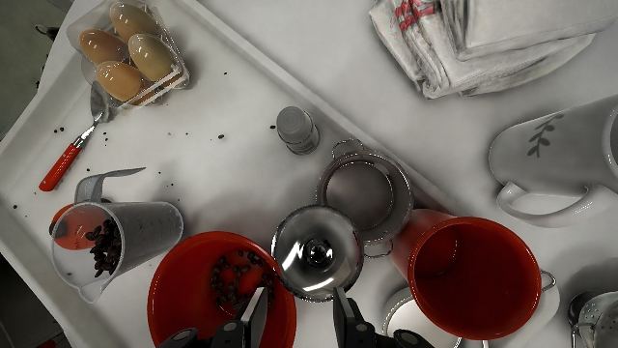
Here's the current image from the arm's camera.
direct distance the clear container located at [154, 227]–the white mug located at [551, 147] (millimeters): 386
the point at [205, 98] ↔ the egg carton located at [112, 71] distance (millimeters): 90
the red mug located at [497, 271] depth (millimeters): 161
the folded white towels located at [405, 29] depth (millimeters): 200
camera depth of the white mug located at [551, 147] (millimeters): 153
